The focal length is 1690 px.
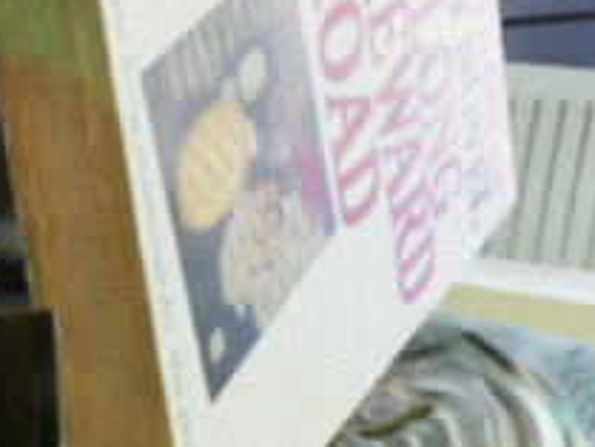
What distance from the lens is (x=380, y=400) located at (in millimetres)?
318

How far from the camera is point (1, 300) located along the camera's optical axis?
0.292 meters

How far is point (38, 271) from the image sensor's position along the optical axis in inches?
8.40

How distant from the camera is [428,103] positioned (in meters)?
0.320

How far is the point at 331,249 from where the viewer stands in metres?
0.270

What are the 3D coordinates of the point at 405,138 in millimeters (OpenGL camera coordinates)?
(19, 15, -307)

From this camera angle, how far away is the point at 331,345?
0.884 ft

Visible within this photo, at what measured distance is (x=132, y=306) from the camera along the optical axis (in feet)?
0.691

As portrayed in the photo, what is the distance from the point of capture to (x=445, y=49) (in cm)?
33.1

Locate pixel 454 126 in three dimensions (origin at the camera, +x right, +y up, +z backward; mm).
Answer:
(30, 19, -335)

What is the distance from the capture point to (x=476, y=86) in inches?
13.82

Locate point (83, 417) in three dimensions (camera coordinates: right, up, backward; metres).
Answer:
(-0.028, -0.025, -0.218)

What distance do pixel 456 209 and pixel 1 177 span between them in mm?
95
